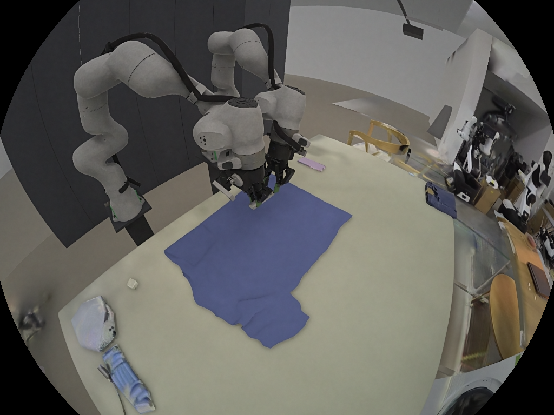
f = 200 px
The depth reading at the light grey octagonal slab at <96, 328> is 0.33 m.
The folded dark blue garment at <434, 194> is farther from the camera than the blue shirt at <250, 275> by 0.37 m.
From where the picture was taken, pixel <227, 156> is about 0.50 m away.
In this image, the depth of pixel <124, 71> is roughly 0.28 m.
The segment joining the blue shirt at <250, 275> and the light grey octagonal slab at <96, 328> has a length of 0.55 m.
